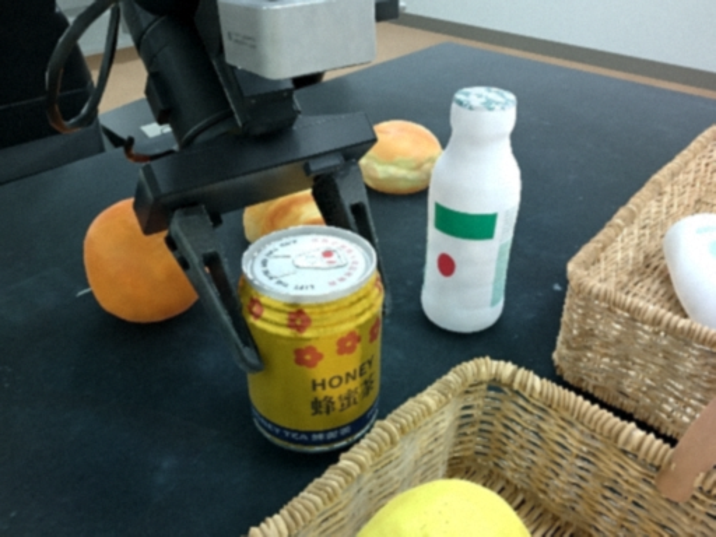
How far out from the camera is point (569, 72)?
0.818m

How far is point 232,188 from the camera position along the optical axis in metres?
0.275

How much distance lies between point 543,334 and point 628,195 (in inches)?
8.48

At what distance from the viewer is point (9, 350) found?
370 mm

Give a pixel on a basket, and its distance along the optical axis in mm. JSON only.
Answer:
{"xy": [444, 395], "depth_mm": 249}

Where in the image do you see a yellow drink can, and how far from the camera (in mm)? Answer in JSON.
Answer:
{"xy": [291, 320], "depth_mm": 253}

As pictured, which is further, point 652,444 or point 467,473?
point 467,473

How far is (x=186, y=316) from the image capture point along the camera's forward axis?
0.396m

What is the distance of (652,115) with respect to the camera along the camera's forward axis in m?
0.688

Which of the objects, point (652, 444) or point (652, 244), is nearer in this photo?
point (652, 444)

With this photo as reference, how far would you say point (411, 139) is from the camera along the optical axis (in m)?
0.515

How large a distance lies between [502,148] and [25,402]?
28.2 centimetres

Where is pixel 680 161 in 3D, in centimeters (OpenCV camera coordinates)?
(21.6, -7.2, 42.8)

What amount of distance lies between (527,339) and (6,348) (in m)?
0.306

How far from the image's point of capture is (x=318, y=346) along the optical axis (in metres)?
0.257

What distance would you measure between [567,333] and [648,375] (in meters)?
0.046

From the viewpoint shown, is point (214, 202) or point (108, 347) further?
point (108, 347)

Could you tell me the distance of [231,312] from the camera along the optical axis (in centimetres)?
27.5

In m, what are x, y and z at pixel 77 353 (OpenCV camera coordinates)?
(-0.162, 0.049, 0.368)
